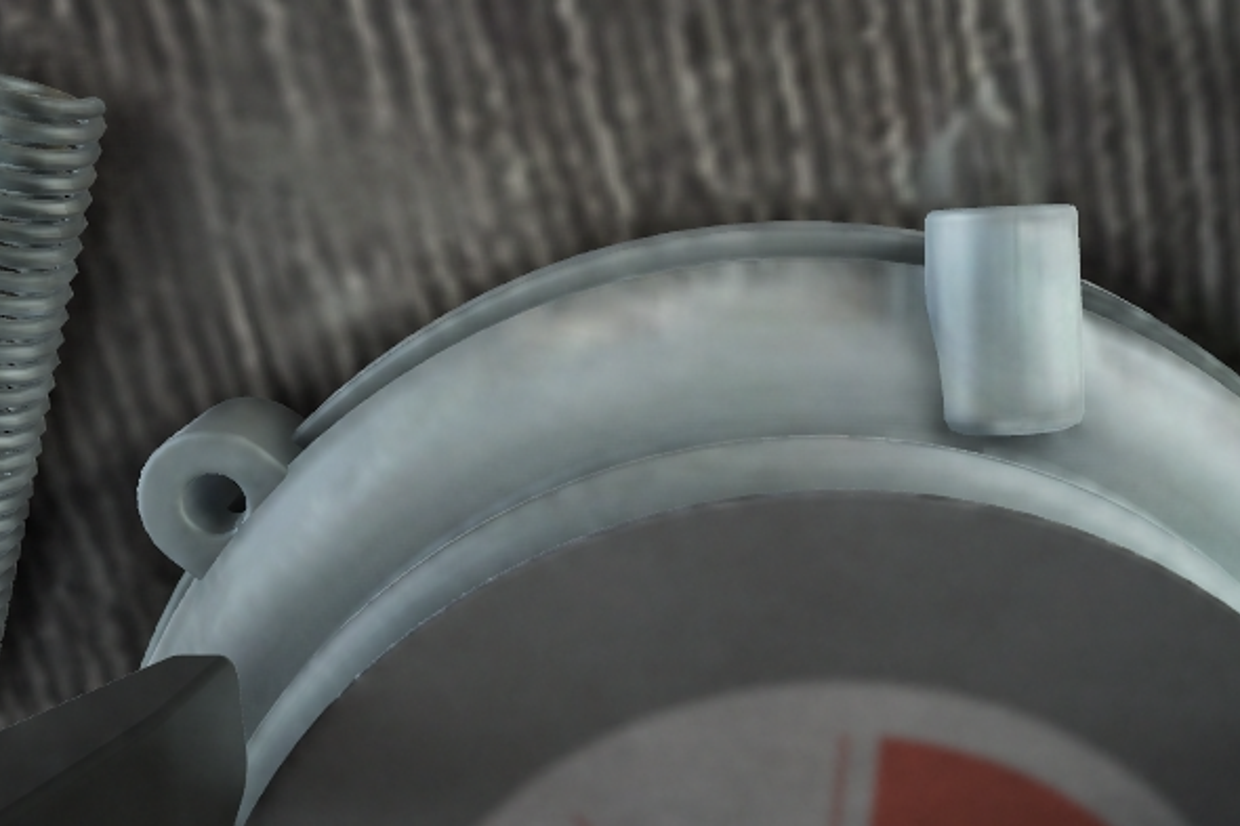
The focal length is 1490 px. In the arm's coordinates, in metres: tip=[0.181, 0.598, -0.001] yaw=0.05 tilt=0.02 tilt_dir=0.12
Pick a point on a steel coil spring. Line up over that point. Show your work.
Steel coil spring: at (1, 118)
Going straight down, the gripper lands at: (808, 683)
Error right in the image ~ -0.068 m
Error up in the image ~ 0.038 m
Image right, in the arm's axes = (cos(yaw), sin(yaw)) = (cos(0.05), sin(0.05)) = (0.999, 0.050)
Image up, in the arm's axes = (-sin(yaw), cos(yaw)) = (-0.050, 0.999)
Move = error right * image right + error up * image up = -0.068 * (0.999, 0.050) + 0.038 * (-0.050, 0.999) = (-0.070, 0.035) m
Target = tip + move = (0.181, 0.598) + (-0.070, 0.035) = (0.111, 0.633) m
Length of the move = sqrt((-0.070)**2 + 0.035**2) = 0.078 m
Lined up already (within 0.02 m)? 0.078 >= 0.02, so no
